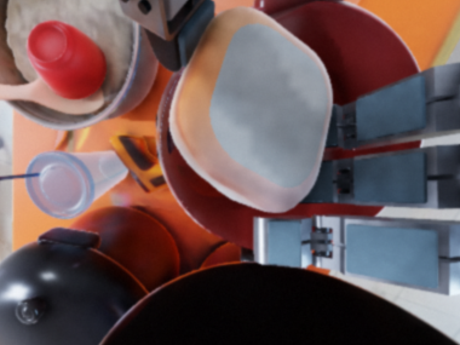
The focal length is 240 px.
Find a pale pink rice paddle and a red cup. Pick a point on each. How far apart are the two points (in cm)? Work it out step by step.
Pale pink rice paddle: pixel (0, 91), depth ≈ 32.3 cm
Red cup: pixel (67, 51), depth ≈ 27.5 cm
Offset in the image plane ≈ 12.0 cm
Depth offset = 32.3 - 27.5 = 4.8 cm
Total distance = √(offset in the image plane² + depth offset²) = √(12.0² + 4.8²) = 12.9 cm
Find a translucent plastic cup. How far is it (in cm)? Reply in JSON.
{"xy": [110, 171], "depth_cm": 39.1}
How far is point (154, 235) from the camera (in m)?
0.437
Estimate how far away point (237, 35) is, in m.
0.095
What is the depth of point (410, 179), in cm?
10.4
